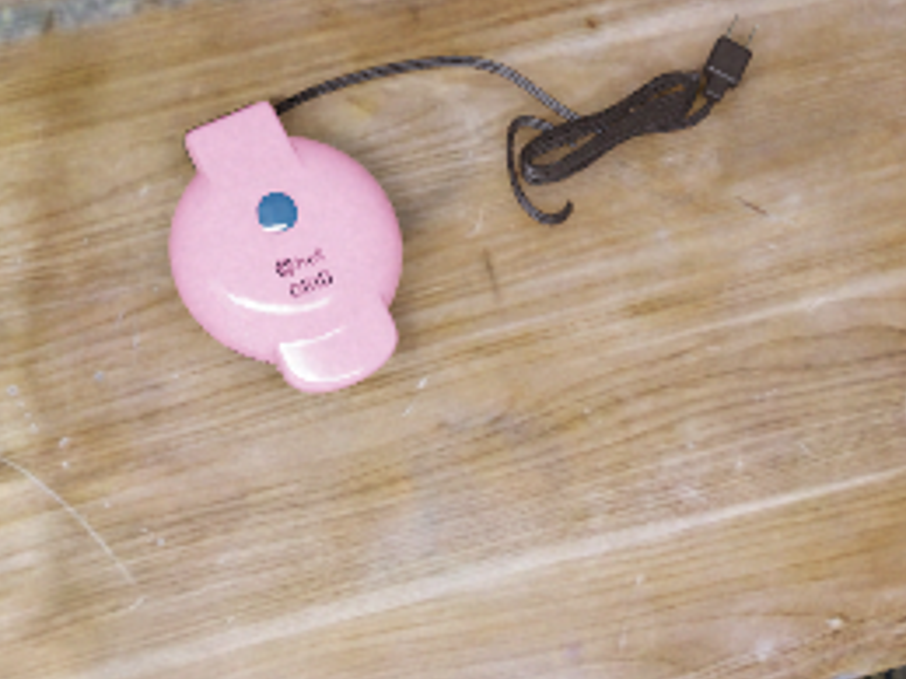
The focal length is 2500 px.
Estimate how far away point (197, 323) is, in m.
1.369
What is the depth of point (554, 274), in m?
1.423
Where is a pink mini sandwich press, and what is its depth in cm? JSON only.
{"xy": [295, 274], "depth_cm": 131.2}
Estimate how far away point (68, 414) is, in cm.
134.8
